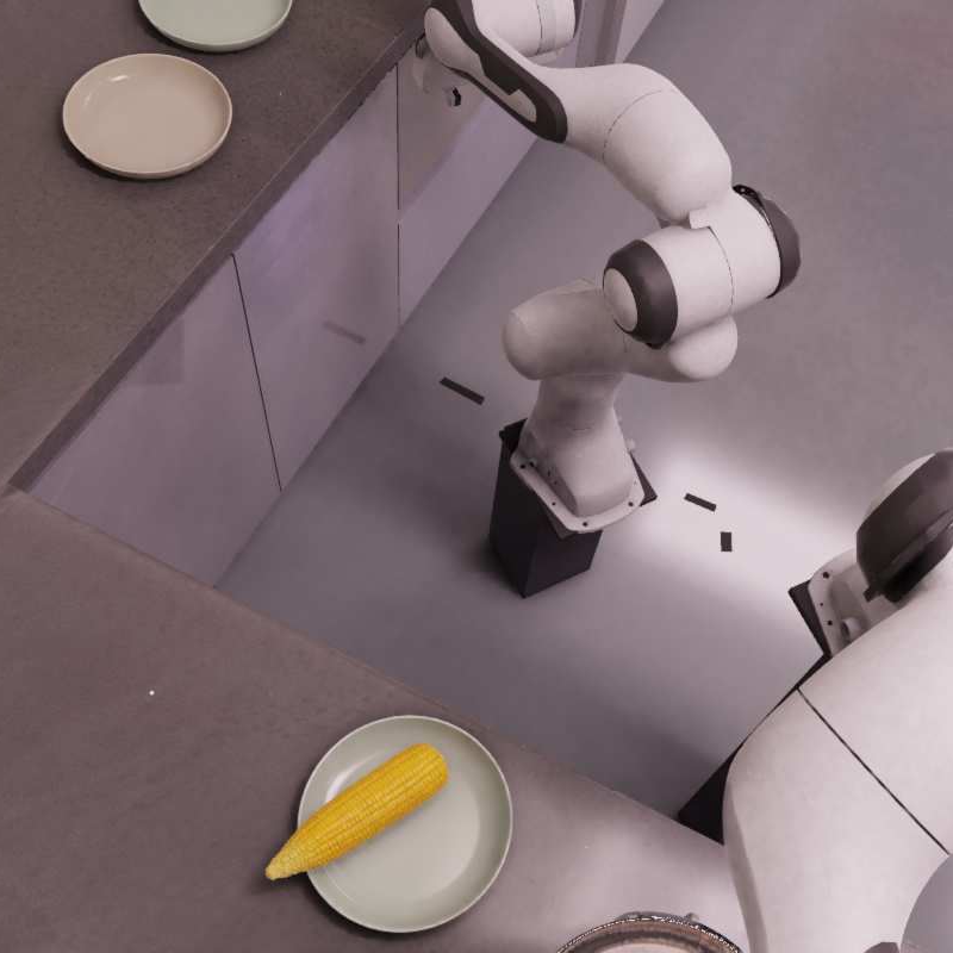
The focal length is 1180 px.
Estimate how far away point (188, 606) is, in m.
1.192
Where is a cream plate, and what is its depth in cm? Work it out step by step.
Position in the image: (156, 104)
Opposite edges: (63, 116), (231, 116)
Apparent size = 231 - 63 = 168 px
Physical size: about 19.8 cm
Distance = focal length * physical size / apparent size = 1180 * 19.8 / 168 = 139.1 cm
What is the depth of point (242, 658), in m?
1.175
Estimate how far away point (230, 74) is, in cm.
153.3
